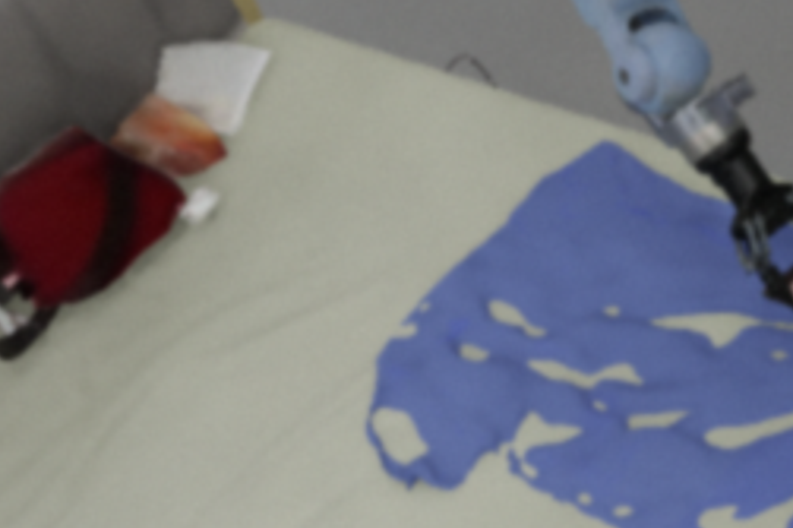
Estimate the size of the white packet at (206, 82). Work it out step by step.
Physical size ≈ 12.3 cm
Edge pixels: (158, 70), (249, 93)
Apparent size = sqrt((249 - 158)^2 + (93 - 70)^2) = 94 px
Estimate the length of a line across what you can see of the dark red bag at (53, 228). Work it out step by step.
Physical size ≈ 18.5 cm
Edge pixels: (9, 171), (102, 290)
Apparent size = sqrt((102 - 9)^2 + (290 - 171)^2) = 151 px
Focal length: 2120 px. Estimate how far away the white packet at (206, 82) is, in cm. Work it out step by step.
Distance = focal length * physical size / apparent size = 2120 * 12.3 / 94 = 277.4 cm
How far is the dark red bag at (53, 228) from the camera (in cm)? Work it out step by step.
Distance = focal length * physical size / apparent size = 2120 * 18.5 / 151 = 259.7 cm
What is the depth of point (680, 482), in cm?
233.4
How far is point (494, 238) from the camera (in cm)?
260.5
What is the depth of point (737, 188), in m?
2.27
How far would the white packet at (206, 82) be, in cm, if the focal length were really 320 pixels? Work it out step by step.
Distance = focal length * physical size / apparent size = 320 * 12.3 / 94 = 41.9 cm
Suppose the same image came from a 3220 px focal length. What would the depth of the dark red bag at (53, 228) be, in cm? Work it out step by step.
Distance = focal length * physical size / apparent size = 3220 * 18.5 / 151 = 394.5 cm
